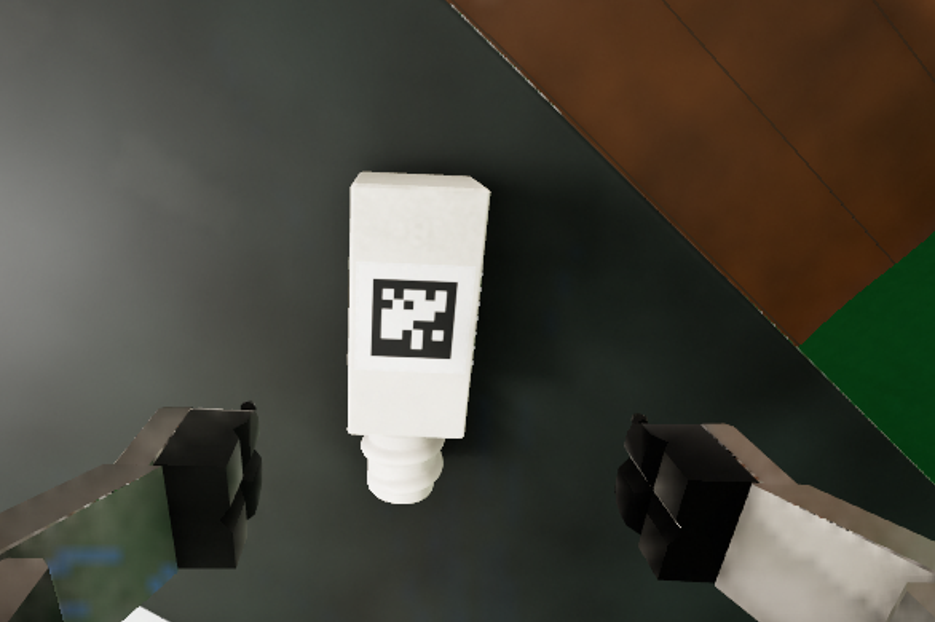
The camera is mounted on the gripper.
Question: Which is closer to the end-of-arm tool, the surface at (852, 418) or the white table leg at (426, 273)?
A) the surface at (852, 418)
B) the white table leg
Answer: B)

Question: State the lateral offset of the surface at (572, 420) with respect to the gripper tips.
A) left: 4.9 cm
B) right: 4.9 cm
Answer: B)

Question: Estimate how much forward motion is left before the fingertips draw level with the surface at (572, 420).
A) 7.0 cm
B) 4.5 cm
Answer: A)

